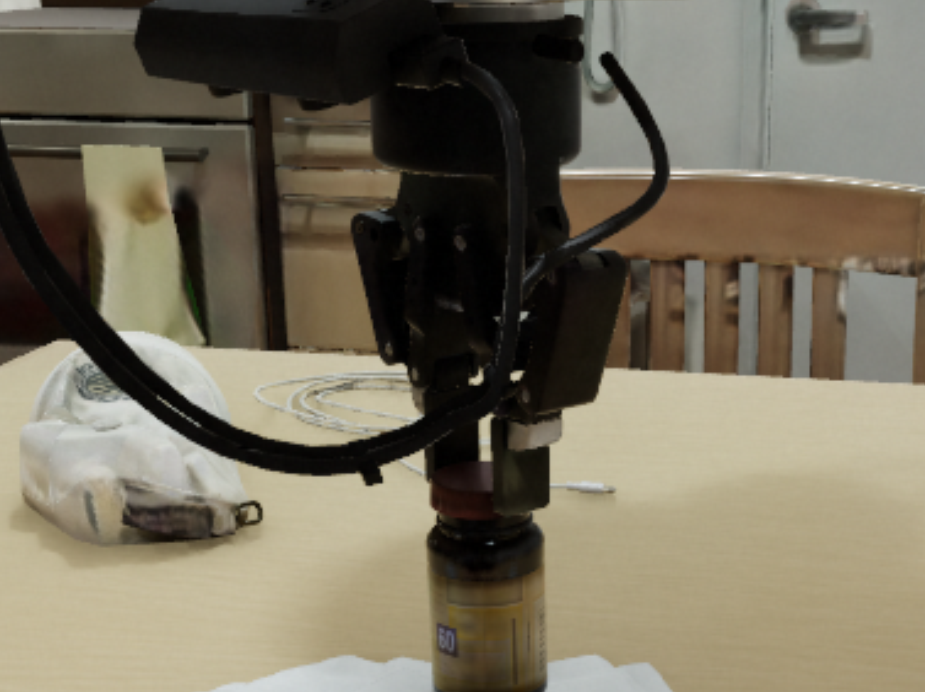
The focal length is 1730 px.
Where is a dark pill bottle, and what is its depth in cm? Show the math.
Position in the image: (482, 622)
Opposite edges: (429, 606), (546, 603)
Apparent size = sqrt((546 - 429)^2 + (606 - 603)^2) = 117 px
Physical size ≈ 4.5 cm
Depth = focal length * physical size / apparent size = 1730 * 4.5 / 117 = 66.5 cm
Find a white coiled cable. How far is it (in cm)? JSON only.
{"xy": [383, 374], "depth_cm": 118.0}
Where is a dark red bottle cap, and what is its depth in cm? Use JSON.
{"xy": [457, 496], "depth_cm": 64.1}
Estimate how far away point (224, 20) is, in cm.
54.1
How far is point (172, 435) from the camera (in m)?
0.92
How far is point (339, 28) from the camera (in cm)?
48.9
